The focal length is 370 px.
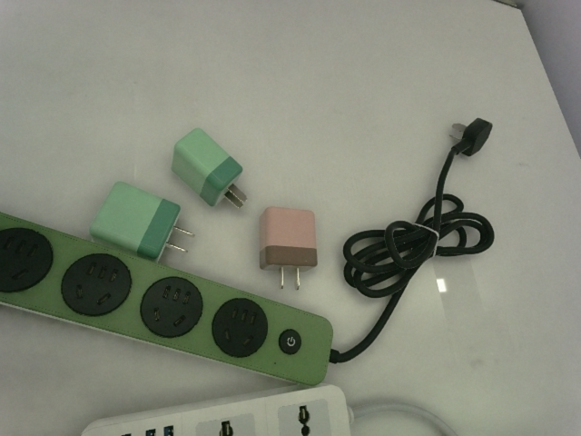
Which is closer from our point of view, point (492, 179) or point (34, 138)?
point (34, 138)

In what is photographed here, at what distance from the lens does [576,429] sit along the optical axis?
0.35 meters

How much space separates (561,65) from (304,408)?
64.4cm

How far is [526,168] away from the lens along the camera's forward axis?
457mm

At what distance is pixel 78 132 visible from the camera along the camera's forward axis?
273mm

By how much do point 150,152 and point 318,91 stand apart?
0.587 feet

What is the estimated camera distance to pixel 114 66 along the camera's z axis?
30.1 centimetres

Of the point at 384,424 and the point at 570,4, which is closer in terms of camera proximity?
the point at 384,424

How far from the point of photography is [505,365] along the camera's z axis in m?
0.34

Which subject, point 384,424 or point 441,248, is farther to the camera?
point 441,248

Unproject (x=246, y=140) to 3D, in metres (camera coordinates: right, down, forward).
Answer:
(-0.038, -0.068, 0.323)

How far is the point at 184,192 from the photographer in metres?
0.29

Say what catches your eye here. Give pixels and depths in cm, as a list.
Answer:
- green plug [210,183]: 25.8 cm
- green power strip [265,344]: 24.2 cm
- pink plug [281,241]: 27.3 cm

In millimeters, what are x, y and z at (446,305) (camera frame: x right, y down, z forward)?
(144, 81, 343)

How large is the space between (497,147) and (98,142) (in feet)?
1.42

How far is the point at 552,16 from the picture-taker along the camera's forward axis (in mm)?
592

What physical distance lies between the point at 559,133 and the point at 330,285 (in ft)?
1.42

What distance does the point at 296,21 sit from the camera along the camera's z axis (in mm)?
396
